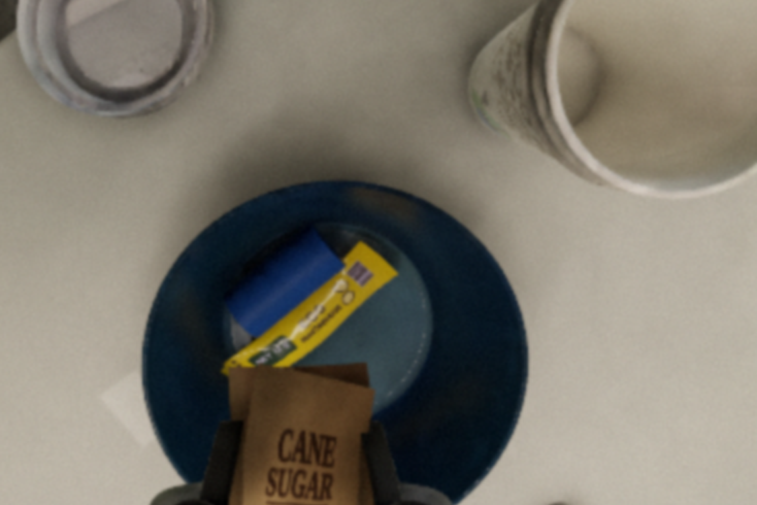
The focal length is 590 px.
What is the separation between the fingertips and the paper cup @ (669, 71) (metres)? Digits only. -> 0.215
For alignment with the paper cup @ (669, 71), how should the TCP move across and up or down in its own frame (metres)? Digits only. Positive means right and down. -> [0.156, -0.114]
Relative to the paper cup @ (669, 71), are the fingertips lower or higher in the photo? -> lower
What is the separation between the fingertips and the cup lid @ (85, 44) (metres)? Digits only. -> 0.223
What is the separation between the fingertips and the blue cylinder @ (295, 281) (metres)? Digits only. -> 0.127
